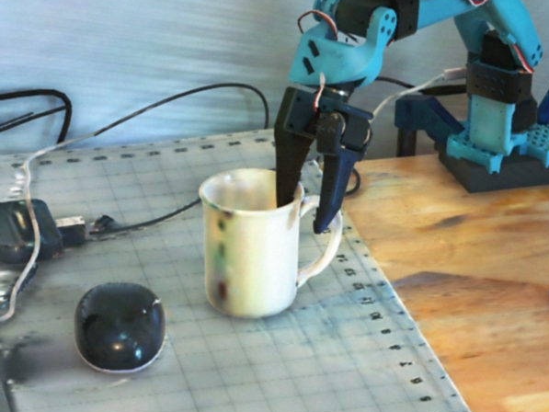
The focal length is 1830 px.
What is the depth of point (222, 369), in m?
1.36
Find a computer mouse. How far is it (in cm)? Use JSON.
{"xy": [122, 318], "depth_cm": 135.2}
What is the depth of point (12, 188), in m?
1.63
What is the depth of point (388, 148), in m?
1.83
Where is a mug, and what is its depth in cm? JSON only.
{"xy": [239, 223], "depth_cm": 138.6}
